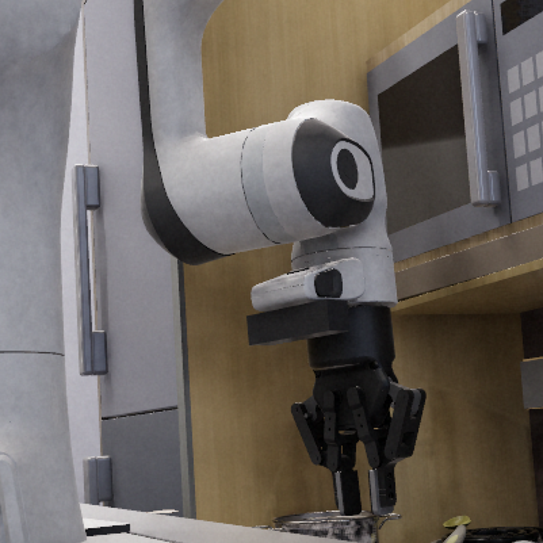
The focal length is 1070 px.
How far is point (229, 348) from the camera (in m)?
1.003
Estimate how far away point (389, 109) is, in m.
1.060
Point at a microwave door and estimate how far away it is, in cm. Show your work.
Pixel: (448, 95)
Opposite edges: (429, 30), (447, 244)
Size in the image = sqrt((447 - 429)^2 + (244 - 30)^2) = 215 px
Actual size: about 20.2 cm
Depth = focal length * actual size / size in the image = 1070 * 20.2 / 215 = 100.5 cm
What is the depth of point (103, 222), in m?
1.240
